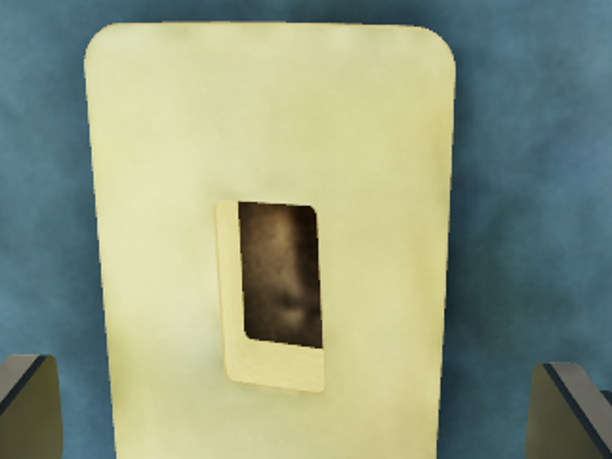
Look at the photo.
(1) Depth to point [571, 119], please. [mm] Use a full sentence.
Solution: From where the picture was taken, point [571, 119] is about 182 mm away.
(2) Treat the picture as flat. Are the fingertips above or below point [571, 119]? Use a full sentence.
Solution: The fingertips appear below point [571, 119] in the picture.
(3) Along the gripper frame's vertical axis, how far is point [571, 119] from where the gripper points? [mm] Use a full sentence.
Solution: The TCP, moving up or down in the gripper's frame to center on point [571, 119], needs to go 46 mm up.
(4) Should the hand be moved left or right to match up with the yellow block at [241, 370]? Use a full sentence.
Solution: To reach the yellow block, the hand has to go left.
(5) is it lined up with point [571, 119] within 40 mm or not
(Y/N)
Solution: N
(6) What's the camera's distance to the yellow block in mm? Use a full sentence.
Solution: From the lens, the yellow block is about 179 mm away.
